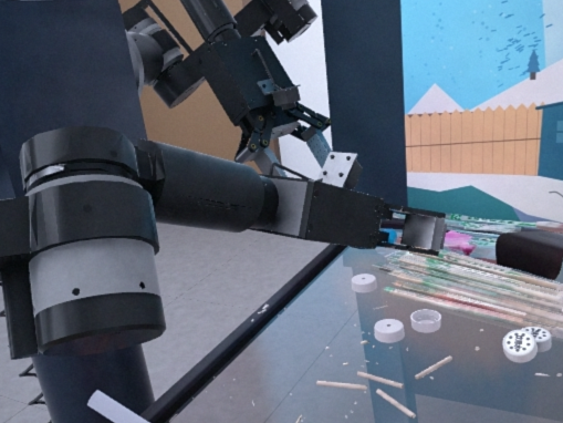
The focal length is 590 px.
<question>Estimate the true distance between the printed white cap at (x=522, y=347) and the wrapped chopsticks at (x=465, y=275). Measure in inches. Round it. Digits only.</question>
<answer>6</answer>
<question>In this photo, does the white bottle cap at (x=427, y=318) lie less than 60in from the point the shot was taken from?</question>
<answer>Yes.</answer>
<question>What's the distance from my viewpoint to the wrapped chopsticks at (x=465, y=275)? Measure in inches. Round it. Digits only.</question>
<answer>27</answer>
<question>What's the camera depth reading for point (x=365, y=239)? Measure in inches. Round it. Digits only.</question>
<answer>18</answer>
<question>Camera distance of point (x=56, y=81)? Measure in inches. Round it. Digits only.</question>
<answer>28</answer>
